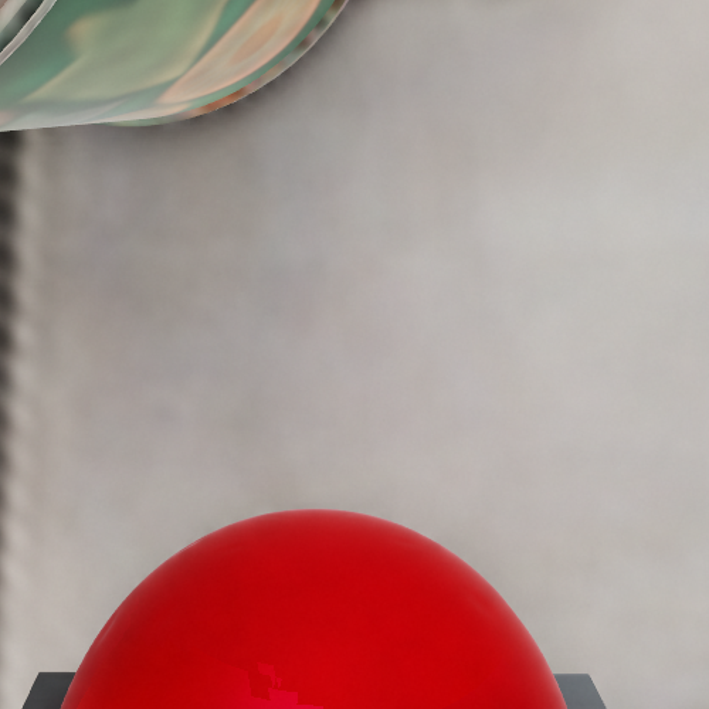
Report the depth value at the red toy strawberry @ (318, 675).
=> 119 mm
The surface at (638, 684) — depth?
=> 184 mm
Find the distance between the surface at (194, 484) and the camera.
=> 194 mm
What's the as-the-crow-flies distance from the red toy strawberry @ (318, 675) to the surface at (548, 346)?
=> 70 mm
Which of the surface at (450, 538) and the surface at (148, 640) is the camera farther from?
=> The surface at (450, 538)
